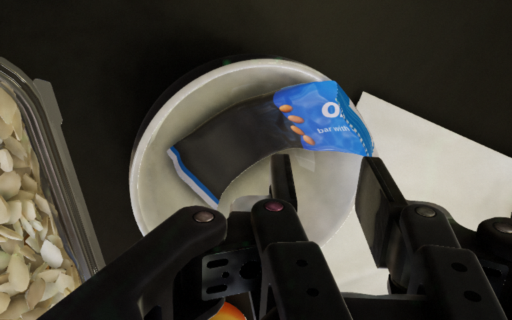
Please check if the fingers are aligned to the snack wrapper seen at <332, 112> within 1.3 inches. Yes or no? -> yes
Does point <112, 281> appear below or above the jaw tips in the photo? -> below
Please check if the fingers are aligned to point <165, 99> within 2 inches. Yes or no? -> no
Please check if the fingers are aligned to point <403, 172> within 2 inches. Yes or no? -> no
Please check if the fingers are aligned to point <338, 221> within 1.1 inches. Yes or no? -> no
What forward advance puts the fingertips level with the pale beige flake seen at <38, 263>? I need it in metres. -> 0.044
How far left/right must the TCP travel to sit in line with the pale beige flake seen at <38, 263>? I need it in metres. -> left 0.132
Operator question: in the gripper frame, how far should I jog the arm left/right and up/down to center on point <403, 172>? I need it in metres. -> right 0.080, down 0.068
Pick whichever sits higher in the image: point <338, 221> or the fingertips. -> the fingertips
